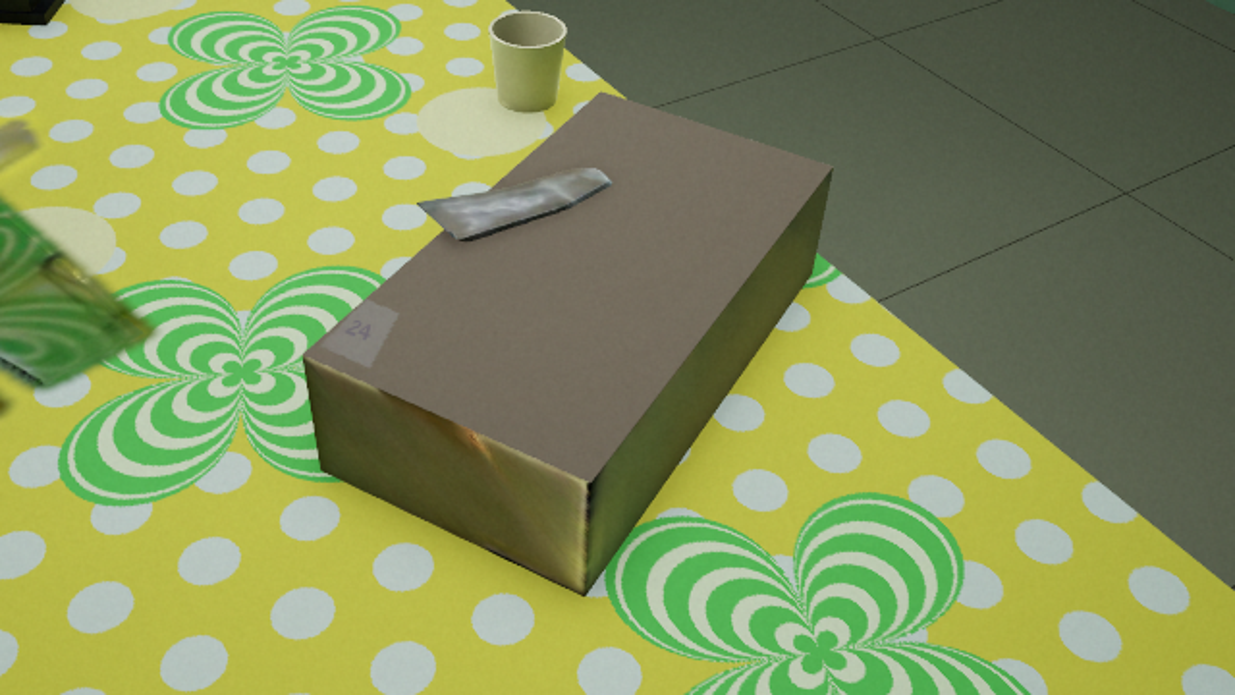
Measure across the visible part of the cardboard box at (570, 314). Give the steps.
Real span ≈ 14.4 cm
Endpoints: (466, 241), (713, 414)
Span in the image = √((713 - 466)² + (414 - 241)²) = 302 px
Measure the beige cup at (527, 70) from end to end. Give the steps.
Real span ≈ 6.8 cm
Endpoints: (527, 11), (527, 113)
Span in the image = 113 - 11 = 102 px
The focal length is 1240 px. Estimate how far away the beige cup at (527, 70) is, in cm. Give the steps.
Depth = focal length × real span / span in the image = 1240 × 6.8 / 102 = 82.7 cm
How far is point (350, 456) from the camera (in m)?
0.551
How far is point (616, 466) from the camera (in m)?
0.498
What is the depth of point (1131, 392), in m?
1.644
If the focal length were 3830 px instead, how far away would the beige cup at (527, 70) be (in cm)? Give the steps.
Depth = focal length × real span / span in the image = 3830 × 6.8 / 102 = 255.3 cm
